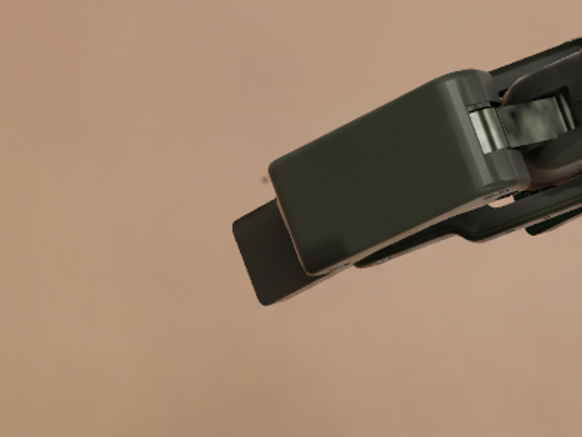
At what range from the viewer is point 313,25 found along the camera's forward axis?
145.5 centimetres

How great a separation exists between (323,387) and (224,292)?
56mm

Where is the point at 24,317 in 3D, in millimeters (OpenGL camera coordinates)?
(-101, -38, -1341)

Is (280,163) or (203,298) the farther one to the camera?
(203,298)

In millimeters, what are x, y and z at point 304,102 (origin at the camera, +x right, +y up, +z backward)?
(5, 47, -1441)

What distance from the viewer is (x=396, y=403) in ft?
4.667

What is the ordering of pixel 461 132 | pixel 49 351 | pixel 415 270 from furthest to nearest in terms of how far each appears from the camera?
pixel 415 270, pixel 49 351, pixel 461 132

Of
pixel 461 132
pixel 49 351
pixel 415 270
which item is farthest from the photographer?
pixel 415 270

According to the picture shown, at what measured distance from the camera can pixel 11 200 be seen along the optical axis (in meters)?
1.352

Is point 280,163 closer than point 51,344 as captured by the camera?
Yes

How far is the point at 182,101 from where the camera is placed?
140.9cm

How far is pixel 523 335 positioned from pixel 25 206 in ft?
0.768

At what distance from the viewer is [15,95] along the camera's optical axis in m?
1.367

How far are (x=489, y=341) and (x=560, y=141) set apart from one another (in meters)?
0.698

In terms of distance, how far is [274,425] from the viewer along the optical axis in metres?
1.388

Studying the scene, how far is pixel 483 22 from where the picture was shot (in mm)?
1505

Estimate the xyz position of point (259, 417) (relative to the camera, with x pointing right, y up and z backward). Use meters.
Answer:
(-0.012, -0.078, -1.385)

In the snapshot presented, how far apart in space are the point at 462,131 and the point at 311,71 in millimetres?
708

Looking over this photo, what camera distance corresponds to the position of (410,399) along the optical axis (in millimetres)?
1427

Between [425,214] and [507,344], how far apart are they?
2.350ft

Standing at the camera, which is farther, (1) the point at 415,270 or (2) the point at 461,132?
(1) the point at 415,270

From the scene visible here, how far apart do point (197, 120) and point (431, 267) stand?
0.120 m

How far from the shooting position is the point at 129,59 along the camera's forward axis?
140.1 centimetres
